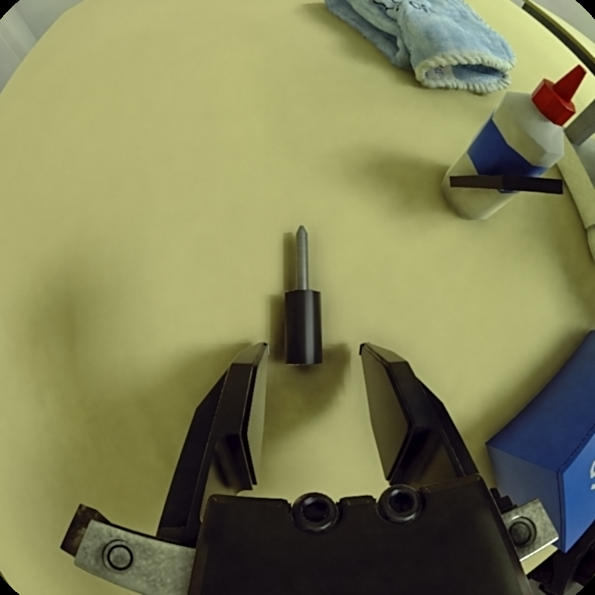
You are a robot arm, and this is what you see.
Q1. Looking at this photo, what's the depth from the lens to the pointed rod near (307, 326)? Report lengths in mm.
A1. 101 mm

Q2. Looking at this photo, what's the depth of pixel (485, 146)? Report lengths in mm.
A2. 87 mm

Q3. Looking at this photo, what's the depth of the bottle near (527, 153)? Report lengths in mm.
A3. 71 mm

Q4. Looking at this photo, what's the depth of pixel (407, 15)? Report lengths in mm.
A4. 106 mm

